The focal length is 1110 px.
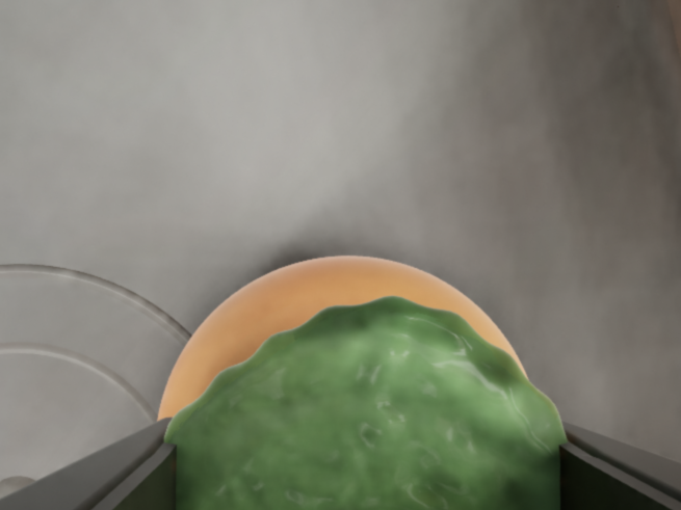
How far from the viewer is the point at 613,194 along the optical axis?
0.437ft

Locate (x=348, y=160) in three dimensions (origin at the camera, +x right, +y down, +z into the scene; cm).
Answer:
(0.1, -1.1, 13.3)

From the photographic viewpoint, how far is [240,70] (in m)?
0.132

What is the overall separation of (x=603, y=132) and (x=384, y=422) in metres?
0.068

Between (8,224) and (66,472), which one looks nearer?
(66,472)

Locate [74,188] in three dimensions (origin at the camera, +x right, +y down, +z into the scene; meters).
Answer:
(-0.032, -0.008, 0.132)

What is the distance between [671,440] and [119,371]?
6.6cm

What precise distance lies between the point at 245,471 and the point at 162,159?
6.3cm

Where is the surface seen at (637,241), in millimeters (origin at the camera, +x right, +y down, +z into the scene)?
(35, -2, 133)

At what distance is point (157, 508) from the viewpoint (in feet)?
0.229

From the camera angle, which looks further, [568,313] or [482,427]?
[568,313]

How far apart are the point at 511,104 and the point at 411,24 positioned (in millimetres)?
15

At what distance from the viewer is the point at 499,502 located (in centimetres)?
7.7

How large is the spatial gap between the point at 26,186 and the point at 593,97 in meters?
0.069

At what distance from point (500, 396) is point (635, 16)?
2.83 inches

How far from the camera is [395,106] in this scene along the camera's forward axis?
133 mm

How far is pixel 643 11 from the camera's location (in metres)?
0.133

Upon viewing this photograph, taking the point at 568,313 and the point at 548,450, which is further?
the point at 568,313

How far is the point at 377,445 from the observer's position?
7.7cm

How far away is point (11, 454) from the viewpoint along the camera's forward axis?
131mm

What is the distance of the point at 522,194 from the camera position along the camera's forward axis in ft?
0.437
